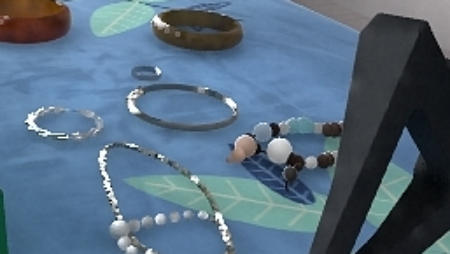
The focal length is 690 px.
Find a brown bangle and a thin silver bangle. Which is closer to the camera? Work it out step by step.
Brown bangle: at (182, 18), depth: about 57.6 cm
Thin silver bangle: at (225, 123), depth: about 40.8 cm
Compare the depths: 40.8 < 57.6
Closer: thin silver bangle
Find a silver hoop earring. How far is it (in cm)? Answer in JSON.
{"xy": [86, 112], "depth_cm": 39.8}
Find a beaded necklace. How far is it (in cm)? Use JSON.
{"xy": [118, 233], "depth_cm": 28.8}
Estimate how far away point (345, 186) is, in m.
0.173
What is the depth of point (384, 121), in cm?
17.1
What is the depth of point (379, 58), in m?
0.176
